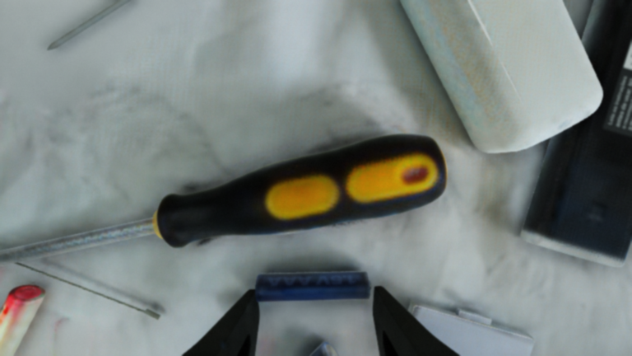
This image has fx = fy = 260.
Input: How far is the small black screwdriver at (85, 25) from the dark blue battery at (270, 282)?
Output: 0.121 metres
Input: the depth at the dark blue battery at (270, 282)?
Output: 0.099 metres
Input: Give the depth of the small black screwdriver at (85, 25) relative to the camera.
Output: 0.101 metres
